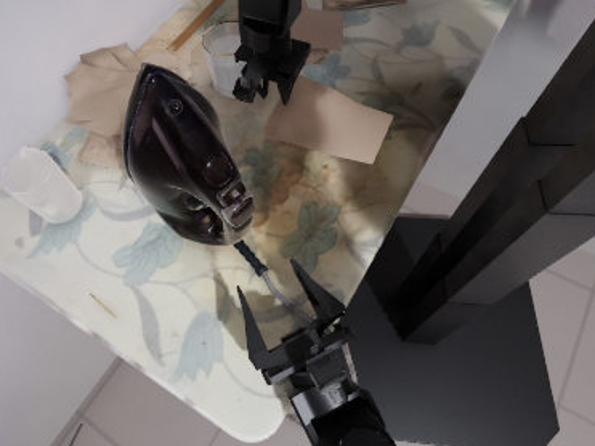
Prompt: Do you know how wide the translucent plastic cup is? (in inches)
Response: 2.8 in

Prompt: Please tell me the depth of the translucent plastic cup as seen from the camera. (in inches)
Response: 24.0 in

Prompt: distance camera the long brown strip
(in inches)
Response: 31.2 in

